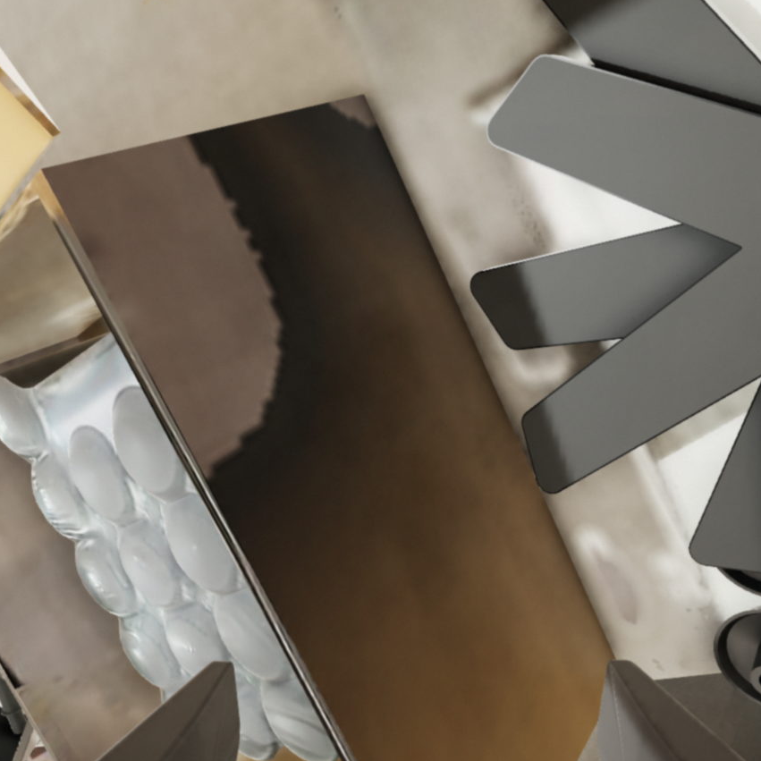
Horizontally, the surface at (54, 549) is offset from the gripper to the left.
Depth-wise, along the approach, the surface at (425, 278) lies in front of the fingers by 0.22 meters.
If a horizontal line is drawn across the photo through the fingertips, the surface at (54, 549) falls above it.
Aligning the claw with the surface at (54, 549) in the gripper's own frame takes 0.20 meters to the left and 0.17 meters down.
